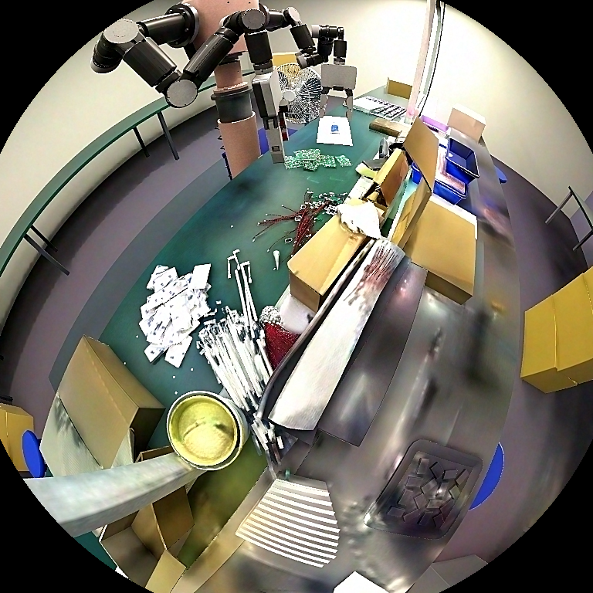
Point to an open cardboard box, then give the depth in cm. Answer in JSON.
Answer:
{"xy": [392, 183], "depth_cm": 51.3}

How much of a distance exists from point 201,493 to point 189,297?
0.438m

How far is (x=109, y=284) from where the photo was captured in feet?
4.506

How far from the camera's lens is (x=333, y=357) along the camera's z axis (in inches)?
12.54

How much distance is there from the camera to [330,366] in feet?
1.027

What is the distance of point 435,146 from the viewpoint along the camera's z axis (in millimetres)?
357

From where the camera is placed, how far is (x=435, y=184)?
1.963 ft

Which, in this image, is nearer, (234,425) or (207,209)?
(234,425)

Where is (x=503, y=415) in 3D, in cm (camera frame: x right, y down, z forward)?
(49.7, 28.6, 32.5)

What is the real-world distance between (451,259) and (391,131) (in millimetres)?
780

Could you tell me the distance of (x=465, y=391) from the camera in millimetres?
368

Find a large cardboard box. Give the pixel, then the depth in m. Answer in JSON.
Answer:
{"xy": [101, 389], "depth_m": 0.301}

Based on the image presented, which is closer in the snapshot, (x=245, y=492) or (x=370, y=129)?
(x=245, y=492)

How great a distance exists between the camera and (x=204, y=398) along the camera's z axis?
0.301 metres

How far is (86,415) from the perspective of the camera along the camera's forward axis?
0.274 m

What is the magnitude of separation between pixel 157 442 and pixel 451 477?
0.613m

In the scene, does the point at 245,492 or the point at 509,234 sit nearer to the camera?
the point at 245,492

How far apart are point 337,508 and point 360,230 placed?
544 millimetres

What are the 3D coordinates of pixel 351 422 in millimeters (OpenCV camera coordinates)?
(81, 185, 291)
